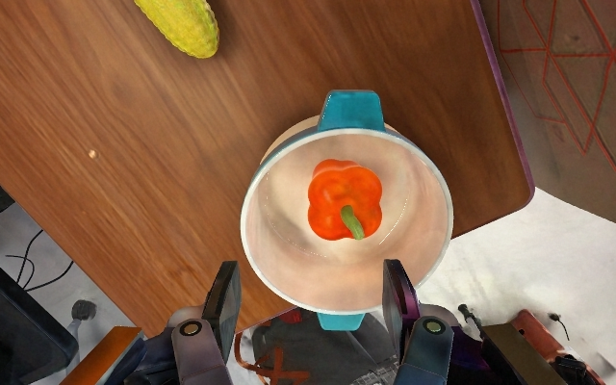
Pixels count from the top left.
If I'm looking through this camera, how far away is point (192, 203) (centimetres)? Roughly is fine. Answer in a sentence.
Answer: The estimated depth of point (192, 203) from the camera is 28 cm.
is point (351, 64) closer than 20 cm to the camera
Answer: No
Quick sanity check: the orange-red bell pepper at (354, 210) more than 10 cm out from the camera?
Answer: Yes
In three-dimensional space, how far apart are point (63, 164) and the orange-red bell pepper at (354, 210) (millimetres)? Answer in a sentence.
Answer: In the real scene, point (63, 164) and the orange-red bell pepper at (354, 210) are separated by 207 mm, point to point.
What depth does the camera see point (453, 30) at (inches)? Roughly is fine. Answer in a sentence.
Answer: In this image, the depth of point (453, 30) is roughly 9 in.
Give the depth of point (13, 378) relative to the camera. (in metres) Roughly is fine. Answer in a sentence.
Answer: Point (13, 378) is at a depth of 0.36 m.
